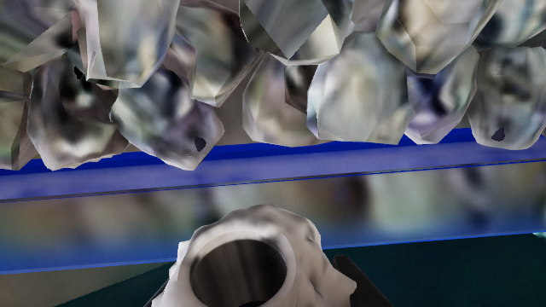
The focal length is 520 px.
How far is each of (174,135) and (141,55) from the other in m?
0.039

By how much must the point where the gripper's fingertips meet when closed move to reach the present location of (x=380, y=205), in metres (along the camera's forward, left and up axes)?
(0.058, -0.038, 0.011)

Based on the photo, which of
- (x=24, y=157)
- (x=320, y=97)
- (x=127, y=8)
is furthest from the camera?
(x=24, y=157)

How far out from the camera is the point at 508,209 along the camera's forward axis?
0.174 metres

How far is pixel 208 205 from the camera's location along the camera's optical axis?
172 mm

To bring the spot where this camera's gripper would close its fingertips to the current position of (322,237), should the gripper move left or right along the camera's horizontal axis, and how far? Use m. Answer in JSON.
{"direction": "right", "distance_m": 0.019}

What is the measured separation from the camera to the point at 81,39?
17.2cm

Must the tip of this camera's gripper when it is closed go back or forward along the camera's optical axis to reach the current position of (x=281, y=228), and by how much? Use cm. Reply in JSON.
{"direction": "back", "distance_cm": 3.3}

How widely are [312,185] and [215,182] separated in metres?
0.033

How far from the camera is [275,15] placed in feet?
0.526

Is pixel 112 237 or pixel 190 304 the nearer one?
pixel 190 304

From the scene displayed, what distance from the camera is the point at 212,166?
21.8 centimetres

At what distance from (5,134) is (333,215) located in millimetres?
118

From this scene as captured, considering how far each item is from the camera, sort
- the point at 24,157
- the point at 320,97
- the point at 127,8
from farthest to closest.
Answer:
1. the point at 24,157
2. the point at 320,97
3. the point at 127,8

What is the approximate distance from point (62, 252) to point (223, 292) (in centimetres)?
9.8

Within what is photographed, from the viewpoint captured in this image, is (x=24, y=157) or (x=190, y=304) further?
(x=24, y=157)

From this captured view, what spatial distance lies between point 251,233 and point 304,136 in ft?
0.347

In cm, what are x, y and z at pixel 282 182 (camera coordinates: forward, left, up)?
(17.2, -0.3, -1.0)

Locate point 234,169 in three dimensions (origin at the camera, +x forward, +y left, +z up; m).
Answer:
(0.206, 0.015, -0.006)

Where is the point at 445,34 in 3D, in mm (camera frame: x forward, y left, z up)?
(160, -53, 37)

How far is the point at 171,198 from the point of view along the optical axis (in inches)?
6.77

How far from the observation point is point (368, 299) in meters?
0.088

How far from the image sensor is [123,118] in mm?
183

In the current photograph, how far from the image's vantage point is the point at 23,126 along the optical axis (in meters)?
0.190

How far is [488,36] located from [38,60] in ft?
0.519

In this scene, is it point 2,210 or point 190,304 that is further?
point 2,210

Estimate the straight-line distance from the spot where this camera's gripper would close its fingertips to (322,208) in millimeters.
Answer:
62
